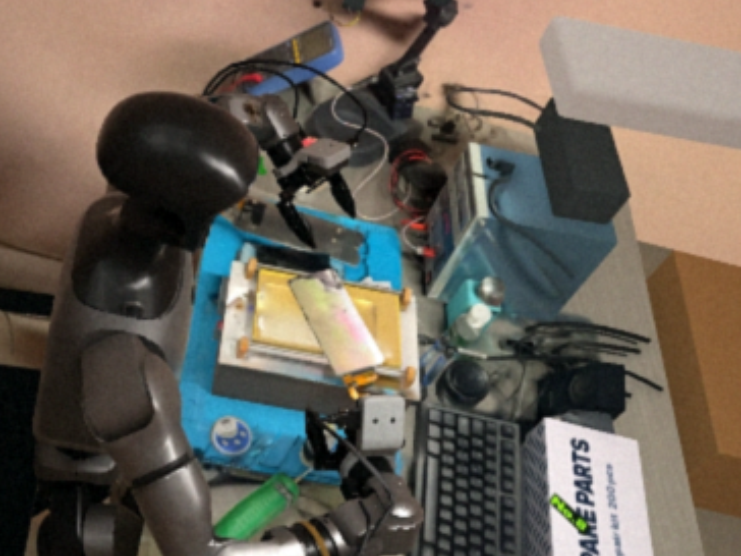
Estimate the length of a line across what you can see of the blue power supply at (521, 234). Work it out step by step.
True size ≈ 27.9 cm
Edge pixels: (427, 215), (608, 252)
Size in pixels = √((608 − 427)² + (252 − 215)²) = 185 px
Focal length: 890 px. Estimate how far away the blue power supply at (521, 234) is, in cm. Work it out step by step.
Depth = focal length × true size ÷ size in pixels = 890 × 27.9 ÷ 185 = 134.2 cm
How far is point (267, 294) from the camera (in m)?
1.152
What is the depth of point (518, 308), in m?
1.370
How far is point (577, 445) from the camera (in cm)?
115.4
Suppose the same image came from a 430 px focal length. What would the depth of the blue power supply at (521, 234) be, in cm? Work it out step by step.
Depth = focal length × true size ÷ size in pixels = 430 × 27.9 ÷ 185 = 64.8 cm
